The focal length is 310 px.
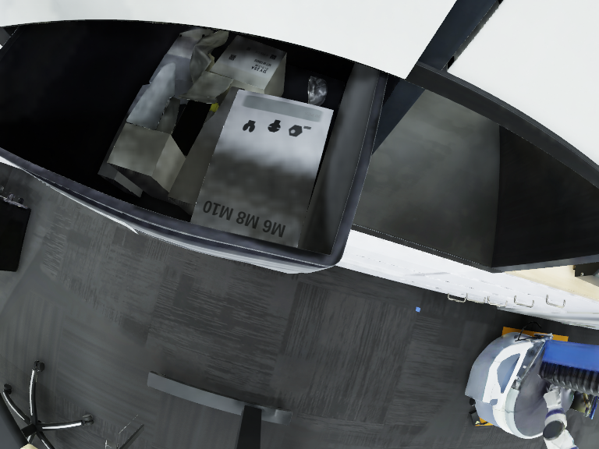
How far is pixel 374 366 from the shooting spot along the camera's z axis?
1301 mm

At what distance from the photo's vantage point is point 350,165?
0.564 feet

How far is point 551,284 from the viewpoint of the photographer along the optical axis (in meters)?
0.55

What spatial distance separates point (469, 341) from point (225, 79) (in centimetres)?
163.2

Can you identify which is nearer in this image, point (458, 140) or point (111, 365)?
point (458, 140)

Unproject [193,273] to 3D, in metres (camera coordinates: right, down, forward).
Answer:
(-0.478, 0.219, 1.303)

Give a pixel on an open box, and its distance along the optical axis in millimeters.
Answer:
(137, 155), 308 millimeters

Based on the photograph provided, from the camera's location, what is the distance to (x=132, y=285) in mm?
1260

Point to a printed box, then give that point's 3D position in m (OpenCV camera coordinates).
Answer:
(264, 183), at (-0.038, -0.044, 0.327)

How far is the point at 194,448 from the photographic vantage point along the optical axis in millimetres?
1137

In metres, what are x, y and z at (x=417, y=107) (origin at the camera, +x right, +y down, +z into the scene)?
(0.230, -0.227, 0.535)

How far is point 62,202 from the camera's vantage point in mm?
1290

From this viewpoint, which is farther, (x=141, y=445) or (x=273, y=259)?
(x=141, y=445)

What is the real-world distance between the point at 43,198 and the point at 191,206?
158.3cm

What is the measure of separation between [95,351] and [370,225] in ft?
4.75

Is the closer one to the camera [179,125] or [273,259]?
[273,259]

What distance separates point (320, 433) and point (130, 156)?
1436 mm

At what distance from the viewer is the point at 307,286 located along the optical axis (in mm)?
1344

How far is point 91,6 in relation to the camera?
0.365 feet

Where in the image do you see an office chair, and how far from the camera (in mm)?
(27, 434), 819 mm
